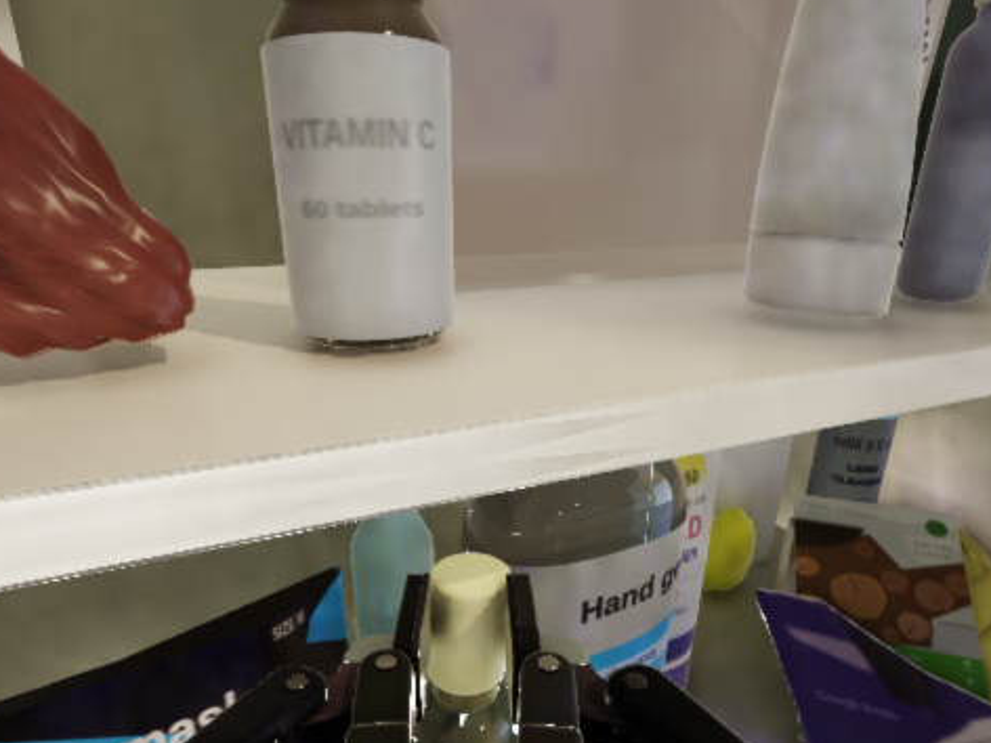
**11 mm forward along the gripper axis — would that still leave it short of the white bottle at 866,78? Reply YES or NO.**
YES

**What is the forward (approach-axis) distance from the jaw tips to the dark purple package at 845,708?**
About 100 mm

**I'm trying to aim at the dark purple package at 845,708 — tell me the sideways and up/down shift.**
193 mm to the right, 130 mm down

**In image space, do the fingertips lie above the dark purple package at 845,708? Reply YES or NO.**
YES

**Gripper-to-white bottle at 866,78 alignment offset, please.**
106 mm to the right, 144 mm up

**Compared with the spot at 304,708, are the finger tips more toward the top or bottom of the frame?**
Top

